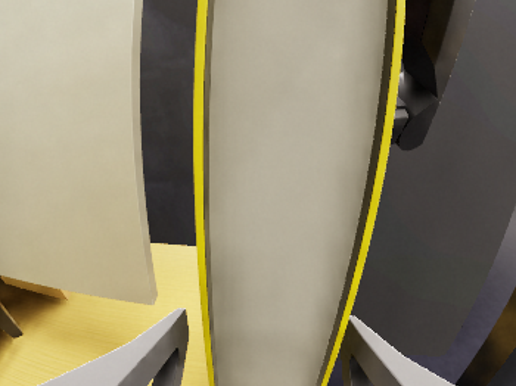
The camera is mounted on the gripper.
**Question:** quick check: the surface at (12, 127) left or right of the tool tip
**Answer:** left

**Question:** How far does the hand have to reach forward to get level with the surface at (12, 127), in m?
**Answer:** 0.125

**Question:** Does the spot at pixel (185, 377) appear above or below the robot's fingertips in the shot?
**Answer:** below

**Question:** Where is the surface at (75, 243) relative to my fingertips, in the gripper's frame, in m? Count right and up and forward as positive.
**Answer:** [-0.174, -0.041, 0.127]

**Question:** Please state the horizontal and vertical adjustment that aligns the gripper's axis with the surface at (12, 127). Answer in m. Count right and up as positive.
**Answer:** [-0.221, 0.070]

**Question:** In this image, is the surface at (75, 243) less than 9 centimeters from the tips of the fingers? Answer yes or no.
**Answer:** no

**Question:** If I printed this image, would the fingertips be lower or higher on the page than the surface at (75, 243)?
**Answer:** lower

